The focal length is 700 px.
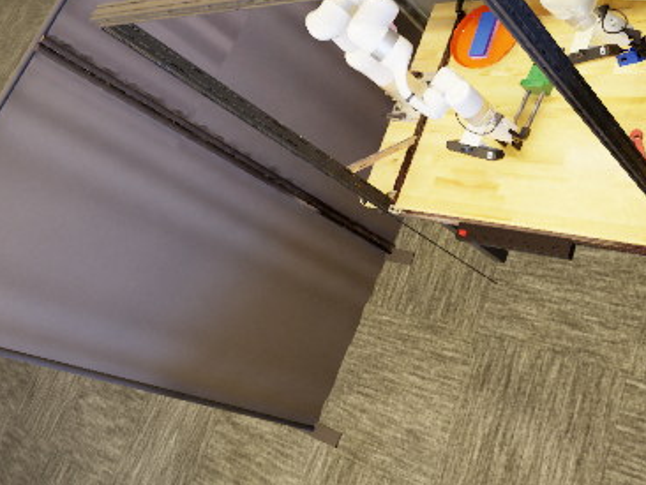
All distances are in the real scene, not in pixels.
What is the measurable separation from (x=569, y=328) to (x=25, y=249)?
5.760 feet

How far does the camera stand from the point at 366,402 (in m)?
2.94

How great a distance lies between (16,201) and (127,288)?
0.45 m

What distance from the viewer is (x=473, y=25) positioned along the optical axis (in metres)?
2.20

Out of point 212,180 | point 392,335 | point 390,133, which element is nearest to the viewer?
point 390,133

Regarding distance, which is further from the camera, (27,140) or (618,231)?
(27,140)

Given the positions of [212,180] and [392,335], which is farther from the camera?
[392,335]

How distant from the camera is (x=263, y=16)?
7.835 feet

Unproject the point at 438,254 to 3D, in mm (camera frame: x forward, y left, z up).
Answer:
(2944, -489, -47)

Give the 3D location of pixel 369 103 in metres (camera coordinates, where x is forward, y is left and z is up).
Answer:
(2.802, -0.191, 0.568)

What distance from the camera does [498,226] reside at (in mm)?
1885

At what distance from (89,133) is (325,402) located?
5.006 ft

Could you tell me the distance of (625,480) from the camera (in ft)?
7.12

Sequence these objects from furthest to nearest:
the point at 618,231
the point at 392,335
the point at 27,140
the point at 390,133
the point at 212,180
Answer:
the point at 392,335 → the point at 212,180 → the point at 390,133 → the point at 27,140 → the point at 618,231

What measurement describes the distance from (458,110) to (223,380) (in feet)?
4.76

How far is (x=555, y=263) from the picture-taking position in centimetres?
256.6

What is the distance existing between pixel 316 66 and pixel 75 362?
4.173ft

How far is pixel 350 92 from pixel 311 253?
654 mm

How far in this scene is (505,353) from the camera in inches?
101.78

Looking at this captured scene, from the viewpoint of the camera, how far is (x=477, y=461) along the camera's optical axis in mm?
2526

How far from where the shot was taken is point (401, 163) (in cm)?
220.4

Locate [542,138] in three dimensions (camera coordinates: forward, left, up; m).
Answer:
(1.876, -0.610, 0.288)
